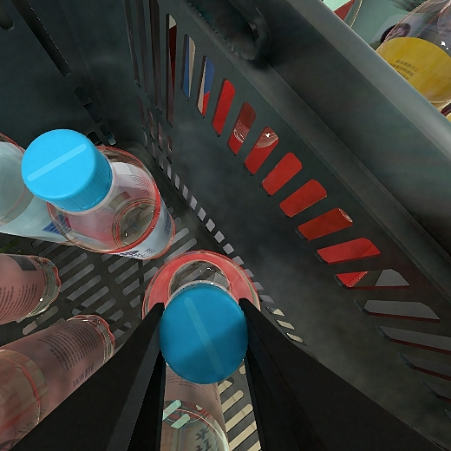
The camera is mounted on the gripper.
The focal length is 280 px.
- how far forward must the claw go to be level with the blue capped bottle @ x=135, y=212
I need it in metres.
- 0.045 metres
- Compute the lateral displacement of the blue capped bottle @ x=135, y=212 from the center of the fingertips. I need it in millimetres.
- 31 millimetres to the left
